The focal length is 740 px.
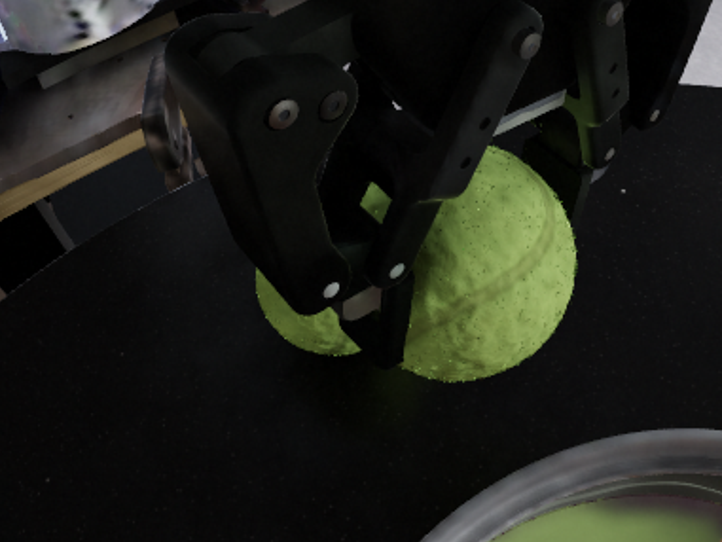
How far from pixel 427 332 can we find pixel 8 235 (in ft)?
1.609

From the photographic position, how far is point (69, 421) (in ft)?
1.092

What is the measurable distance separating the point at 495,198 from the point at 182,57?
92 millimetres

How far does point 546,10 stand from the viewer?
138 millimetres

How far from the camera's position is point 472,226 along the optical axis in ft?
0.579

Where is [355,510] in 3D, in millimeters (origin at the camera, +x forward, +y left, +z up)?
(290, 3, -98)

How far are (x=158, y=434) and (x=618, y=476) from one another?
0.916 feet

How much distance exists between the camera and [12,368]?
1.166 ft

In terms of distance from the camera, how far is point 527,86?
0.151 m

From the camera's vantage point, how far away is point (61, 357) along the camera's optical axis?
355 millimetres

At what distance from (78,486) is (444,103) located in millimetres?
262

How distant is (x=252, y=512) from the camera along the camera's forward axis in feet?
0.970

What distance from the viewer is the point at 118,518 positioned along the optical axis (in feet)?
0.987

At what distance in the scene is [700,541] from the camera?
0.335 ft

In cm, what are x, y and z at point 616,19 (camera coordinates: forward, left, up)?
(13.7, -5.1, 5.1)

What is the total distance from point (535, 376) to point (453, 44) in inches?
8.43

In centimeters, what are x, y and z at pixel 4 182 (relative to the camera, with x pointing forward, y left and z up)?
(47.3, 25.0, 6.2)
